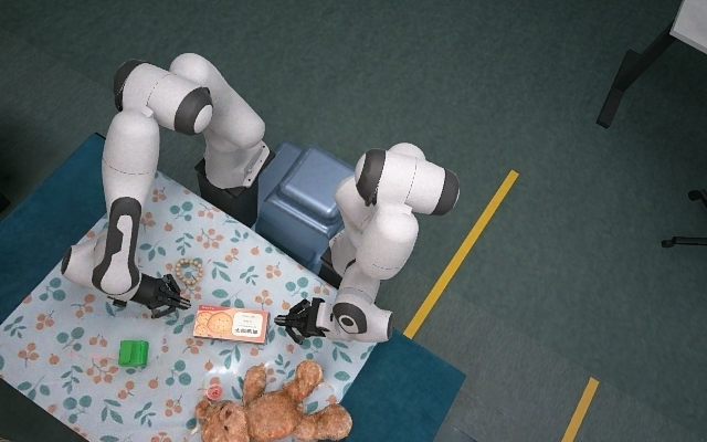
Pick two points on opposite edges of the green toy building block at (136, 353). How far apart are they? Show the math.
Physical size ≈ 7.3 cm
Endpoints: (119, 353), (147, 353)
Apparent size = 147 - 119 = 28 px
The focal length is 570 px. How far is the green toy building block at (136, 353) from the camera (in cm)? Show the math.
Distance from the camera = focal length × physical size / apparent size = 570 × 7.3 / 28 = 148.6 cm
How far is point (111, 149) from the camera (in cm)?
116.0
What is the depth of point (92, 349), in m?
1.577
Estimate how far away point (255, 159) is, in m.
1.844
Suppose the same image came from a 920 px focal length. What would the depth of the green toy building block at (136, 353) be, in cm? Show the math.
Distance from the camera = focal length × physical size / apparent size = 920 × 7.3 / 28 = 239.9 cm
